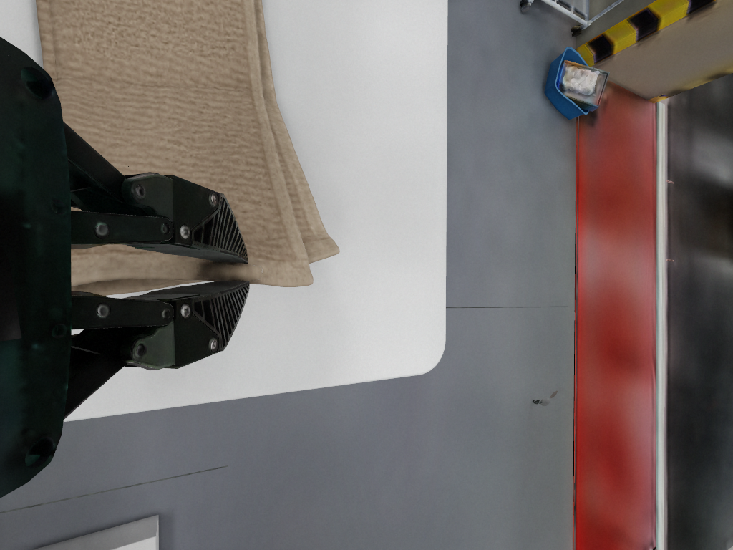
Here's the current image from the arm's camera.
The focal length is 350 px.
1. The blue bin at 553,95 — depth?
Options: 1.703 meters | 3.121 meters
1.703 meters
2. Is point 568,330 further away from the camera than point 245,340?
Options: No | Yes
Yes
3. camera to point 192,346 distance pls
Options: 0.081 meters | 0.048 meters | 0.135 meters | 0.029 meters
0.135 meters
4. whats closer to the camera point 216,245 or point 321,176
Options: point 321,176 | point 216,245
point 216,245
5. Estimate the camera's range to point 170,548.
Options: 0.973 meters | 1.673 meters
0.973 meters
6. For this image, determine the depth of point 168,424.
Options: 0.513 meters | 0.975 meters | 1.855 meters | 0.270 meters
0.975 meters
